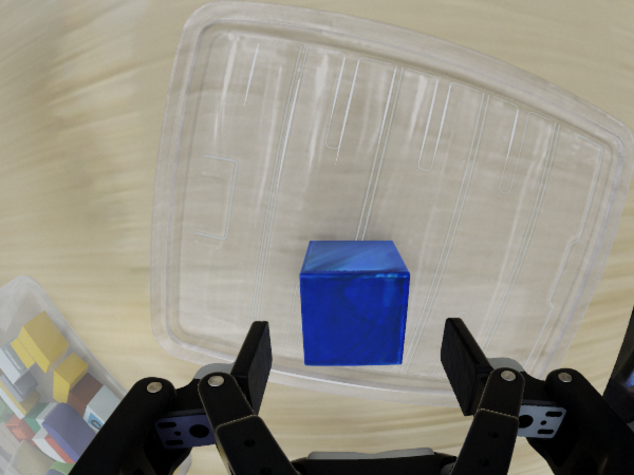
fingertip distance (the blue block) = 21mm.
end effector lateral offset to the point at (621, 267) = Right: 221mm.
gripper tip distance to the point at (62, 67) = 265mm.
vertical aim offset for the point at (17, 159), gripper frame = Up: 90mm.
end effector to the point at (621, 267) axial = 66mm.
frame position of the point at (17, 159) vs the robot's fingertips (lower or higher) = Higher.
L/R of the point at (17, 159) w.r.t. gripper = Left.
